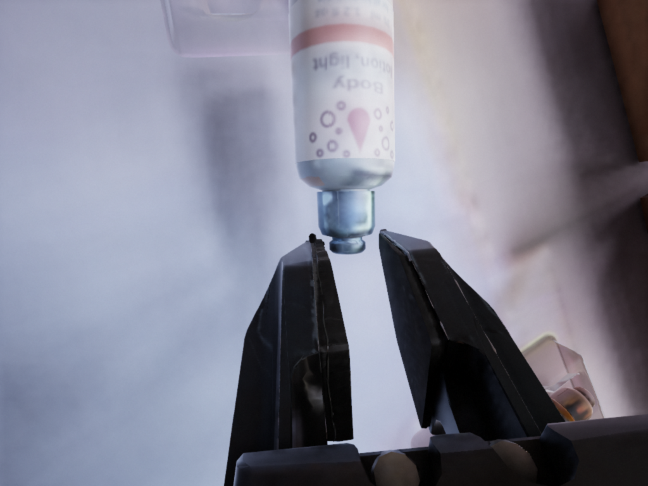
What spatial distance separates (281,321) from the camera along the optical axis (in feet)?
0.205

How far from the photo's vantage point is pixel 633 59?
7.15 inches

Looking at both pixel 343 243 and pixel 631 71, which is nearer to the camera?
pixel 343 243

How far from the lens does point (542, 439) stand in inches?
1.21

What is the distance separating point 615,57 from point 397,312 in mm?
206

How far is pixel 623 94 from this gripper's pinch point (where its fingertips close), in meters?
0.194

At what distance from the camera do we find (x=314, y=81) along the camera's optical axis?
0.089 metres

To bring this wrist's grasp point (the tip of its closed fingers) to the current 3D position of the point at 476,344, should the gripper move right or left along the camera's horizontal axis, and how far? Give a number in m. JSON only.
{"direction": "right", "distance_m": 0.017}

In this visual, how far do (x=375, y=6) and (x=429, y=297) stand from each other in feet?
0.237

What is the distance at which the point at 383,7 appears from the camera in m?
0.089

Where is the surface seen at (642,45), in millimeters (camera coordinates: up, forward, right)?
(98, 176, 158)

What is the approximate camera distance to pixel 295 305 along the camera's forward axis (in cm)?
6.6

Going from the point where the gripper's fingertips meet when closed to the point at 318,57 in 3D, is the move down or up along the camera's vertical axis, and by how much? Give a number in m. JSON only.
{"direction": "up", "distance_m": 0.046}

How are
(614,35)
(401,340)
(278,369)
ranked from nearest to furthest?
(278,369), (401,340), (614,35)

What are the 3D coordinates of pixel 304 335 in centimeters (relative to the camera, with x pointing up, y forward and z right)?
(-1.5, 5.9, -0.3)

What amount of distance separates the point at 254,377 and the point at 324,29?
0.264 feet

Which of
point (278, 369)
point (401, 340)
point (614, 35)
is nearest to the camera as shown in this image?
point (278, 369)

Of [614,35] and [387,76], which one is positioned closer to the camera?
[387,76]

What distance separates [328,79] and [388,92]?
1.7 cm

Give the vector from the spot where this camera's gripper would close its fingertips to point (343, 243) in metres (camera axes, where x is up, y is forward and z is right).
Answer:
(-0.001, -0.006, -0.002)

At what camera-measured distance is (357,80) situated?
88 millimetres

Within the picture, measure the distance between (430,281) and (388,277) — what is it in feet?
0.091

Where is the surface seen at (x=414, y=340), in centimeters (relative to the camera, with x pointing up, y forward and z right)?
(-1.9, 7.0, 1.8)

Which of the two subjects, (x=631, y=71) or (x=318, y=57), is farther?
(x=631, y=71)

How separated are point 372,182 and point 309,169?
1.7 centimetres

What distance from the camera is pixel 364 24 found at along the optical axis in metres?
0.087

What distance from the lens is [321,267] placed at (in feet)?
0.248
